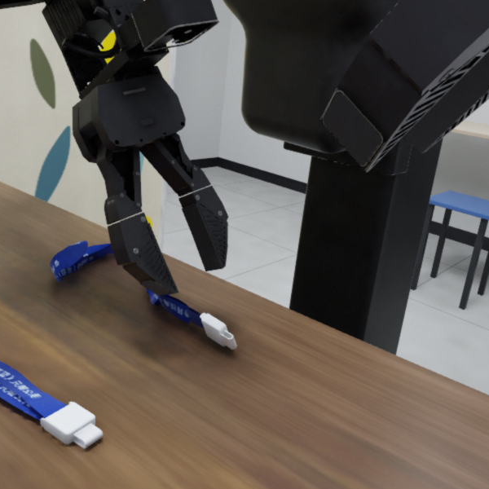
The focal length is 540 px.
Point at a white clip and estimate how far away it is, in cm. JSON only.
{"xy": [210, 325], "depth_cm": 48.5}
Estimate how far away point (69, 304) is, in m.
0.539
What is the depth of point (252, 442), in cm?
37.8
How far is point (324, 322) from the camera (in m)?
0.904
